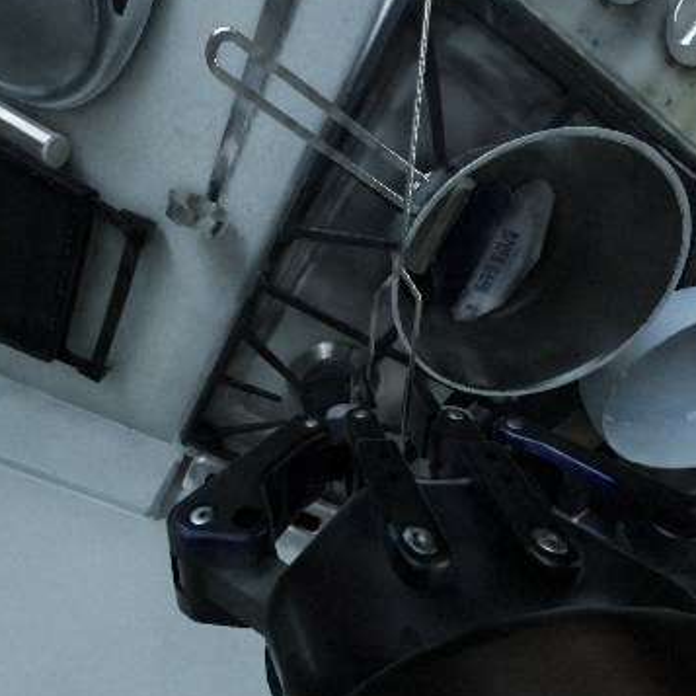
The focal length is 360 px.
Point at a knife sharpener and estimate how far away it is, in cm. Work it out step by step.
Pixel: (492, 262)
Edges: (455, 220), (530, 270)
Span in the image = √((530 − 455)² + (270 − 220)²) = 90 px
Physical span ≈ 7.4 cm
Distance = focal length × physical span / span in the image = 360 × 7.4 / 90 = 29.6 cm
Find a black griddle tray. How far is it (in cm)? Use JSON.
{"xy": [14, 242], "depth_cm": 36.3}
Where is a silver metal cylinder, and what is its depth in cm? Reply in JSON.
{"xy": [18, 133], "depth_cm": 30.8}
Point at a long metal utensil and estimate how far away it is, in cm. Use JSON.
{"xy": [211, 227], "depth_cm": 31.8}
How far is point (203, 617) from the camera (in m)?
0.082
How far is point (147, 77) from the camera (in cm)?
30.6
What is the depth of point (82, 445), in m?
0.470
